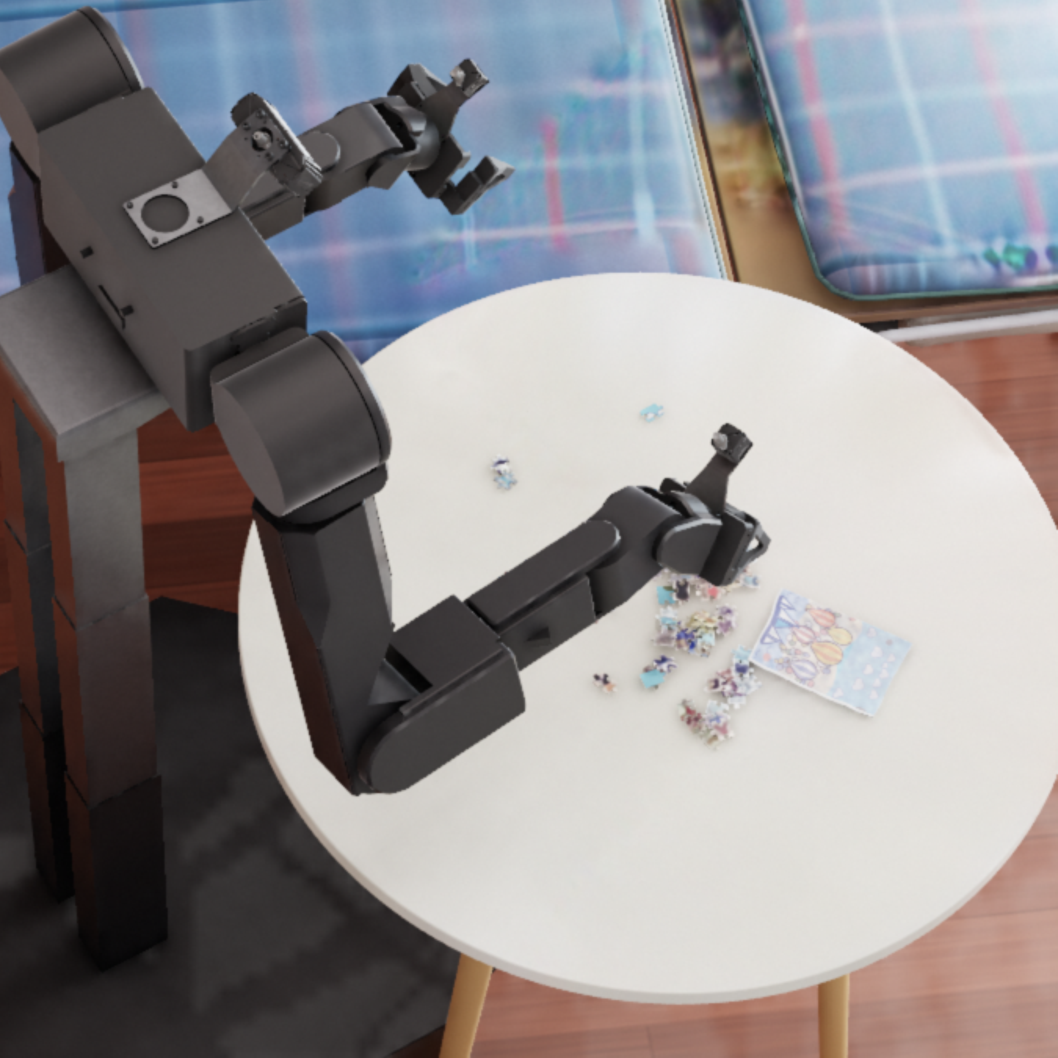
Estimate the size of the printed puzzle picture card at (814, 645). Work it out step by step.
True size ≈ 12.8 cm
Edges: (766, 624), (891, 680)
Size in pixels = √((891 - 766)² + (680 - 624)²) = 137 px
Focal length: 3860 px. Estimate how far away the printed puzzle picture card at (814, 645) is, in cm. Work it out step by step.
Depth = focal length · true size / size in pixels = 3860 · 12.8 / 137 = 360.6 cm
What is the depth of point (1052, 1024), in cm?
426.3
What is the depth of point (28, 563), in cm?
353.2
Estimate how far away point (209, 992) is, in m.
4.02
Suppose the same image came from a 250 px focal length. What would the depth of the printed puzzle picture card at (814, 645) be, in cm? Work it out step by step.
Depth = focal length · true size / size in pixels = 250 · 12.8 / 137 = 23.4 cm
